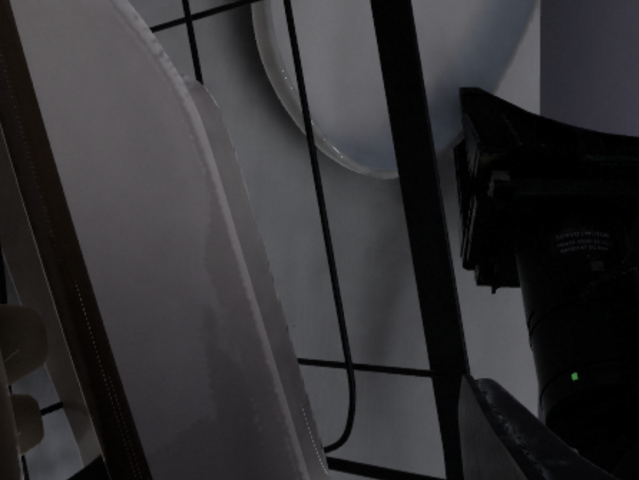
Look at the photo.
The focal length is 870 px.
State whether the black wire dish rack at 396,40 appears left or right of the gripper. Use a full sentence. Aligning the TCP with the black wire dish rack at 396,40 requires a shift to the right.
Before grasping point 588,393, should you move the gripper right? Yes.
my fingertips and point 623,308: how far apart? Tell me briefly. Point 623,308 sits 28.7 cm from the gripper's fingertips.
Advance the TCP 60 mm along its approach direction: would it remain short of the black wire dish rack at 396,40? Yes.
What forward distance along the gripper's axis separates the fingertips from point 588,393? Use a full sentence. Moving straight along its axis, the tool tip reaches the level of point 588,393 after 12.3 cm.
